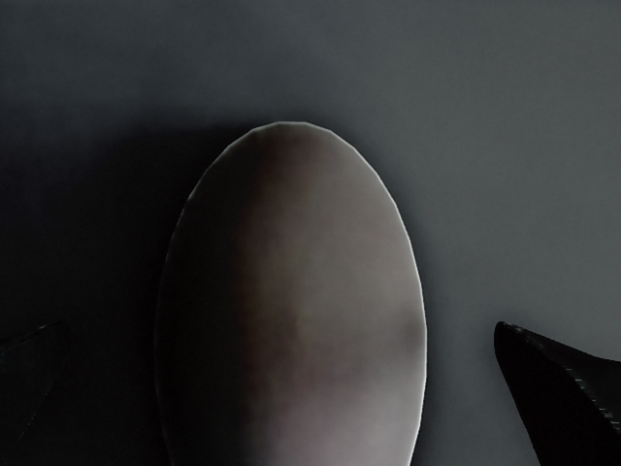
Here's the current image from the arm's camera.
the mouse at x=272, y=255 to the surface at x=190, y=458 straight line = 1.6 inches.
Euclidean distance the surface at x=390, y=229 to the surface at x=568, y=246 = 2.1 inches.
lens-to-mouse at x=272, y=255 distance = 4.6 inches.
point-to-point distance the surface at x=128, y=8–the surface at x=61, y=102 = 1.2 inches.
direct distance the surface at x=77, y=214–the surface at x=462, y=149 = 3.8 inches.
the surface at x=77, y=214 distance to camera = 6.0 inches.
